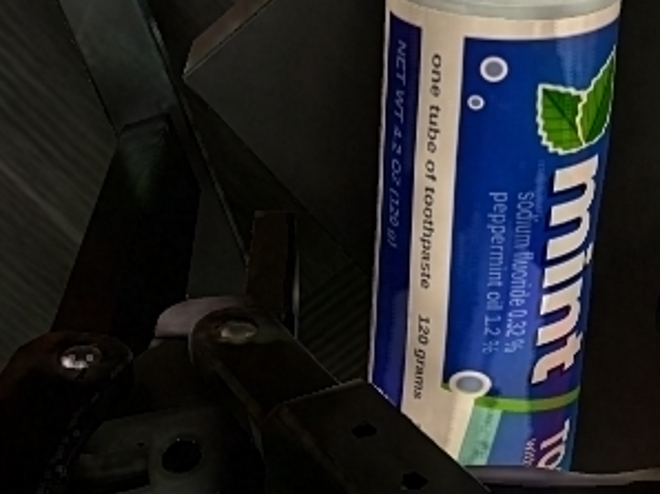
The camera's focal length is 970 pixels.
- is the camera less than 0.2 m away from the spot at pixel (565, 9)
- Yes.
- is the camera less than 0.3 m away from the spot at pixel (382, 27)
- Yes.
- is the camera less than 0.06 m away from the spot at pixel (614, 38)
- No.
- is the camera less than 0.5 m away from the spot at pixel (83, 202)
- No.
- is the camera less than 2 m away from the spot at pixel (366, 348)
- Yes.
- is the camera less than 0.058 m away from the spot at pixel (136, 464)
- No.
